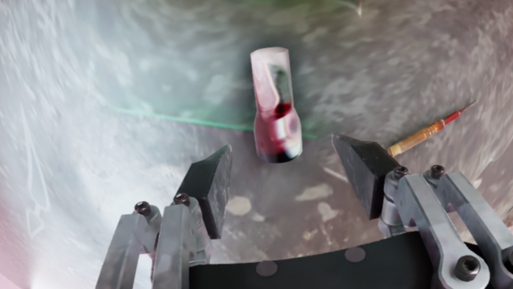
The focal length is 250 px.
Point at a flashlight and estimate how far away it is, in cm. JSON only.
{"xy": [281, 137], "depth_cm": 16.7}
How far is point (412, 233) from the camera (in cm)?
4.6
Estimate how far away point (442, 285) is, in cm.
2.7
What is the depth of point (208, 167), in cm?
9.6
